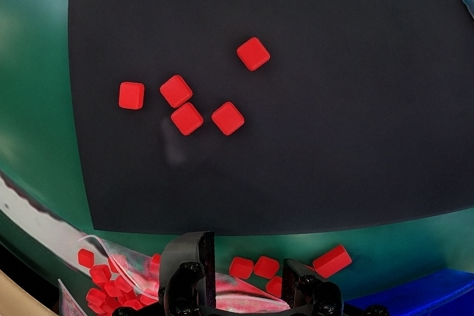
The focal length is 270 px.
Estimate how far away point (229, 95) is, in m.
0.127
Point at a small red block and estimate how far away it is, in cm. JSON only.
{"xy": [133, 95], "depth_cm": 11.9}
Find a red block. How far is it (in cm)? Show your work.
Location: (230, 120)
Endpoints: (219, 108), (236, 128)
Apparent span = √((236 − 219)² + (128 − 108)²) = 26 px
True span ≈ 1.2 cm
Distance = focal length × true span ÷ apparent span = 270 × 1.2 ÷ 26 = 12.5 cm
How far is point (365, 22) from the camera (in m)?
0.119
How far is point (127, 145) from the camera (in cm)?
13.1
